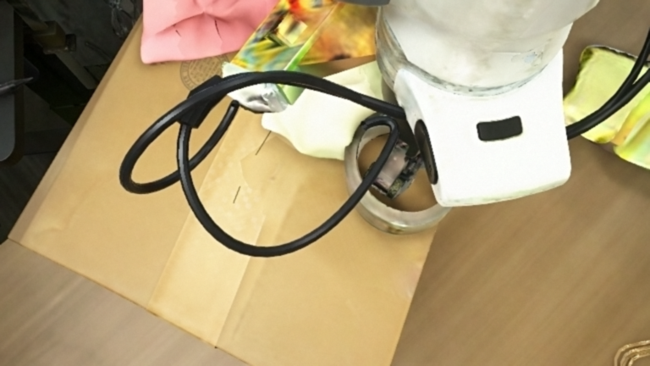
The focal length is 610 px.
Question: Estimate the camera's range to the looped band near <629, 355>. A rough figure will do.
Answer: 0.74 m

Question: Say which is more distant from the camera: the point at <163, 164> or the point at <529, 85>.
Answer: The point at <163, 164>

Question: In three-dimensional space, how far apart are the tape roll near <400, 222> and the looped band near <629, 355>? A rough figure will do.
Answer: 0.44 m

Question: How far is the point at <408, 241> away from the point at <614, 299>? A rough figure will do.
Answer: 0.38 m

